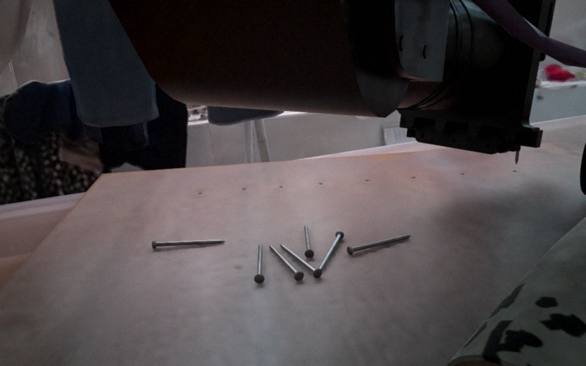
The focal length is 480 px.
Range to the nail at [316, 275]?
A. 21.9 cm
B. 12.8 cm
Answer: A
Compute the norm of the vector from the nail at [316, 275] to pixel [293, 322].
Answer: 3.4 cm
depth from camera for pixel [144, 45]
A. 13.3 cm
B. 8.7 cm
Answer: A
Pixel [319, 90] and pixel [251, 309]: which one is nearer to the camera?
A. pixel [251, 309]
B. pixel [319, 90]
Answer: B
What distance is pixel [452, 82] from the camera at?
A. 37.9 cm
B. 68.2 cm
C. 21.1 cm
D. 122.6 cm
Answer: C
What's the distance from my viewpoint to pixel [293, 322]?
A. 88.6 cm
B. 41.0 cm
C. 19.0 cm
Answer: C
I'd like the distance from the camera to pixel [200, 45].
A. 17.6 cm
B. 35.5 cm
C. 12.4 cm
D. 25.0 cm
Answer: C
I need to know if pixel [390, 65] is closer than 5 cm to the camera.
A. Yes
B. No
Answer: B
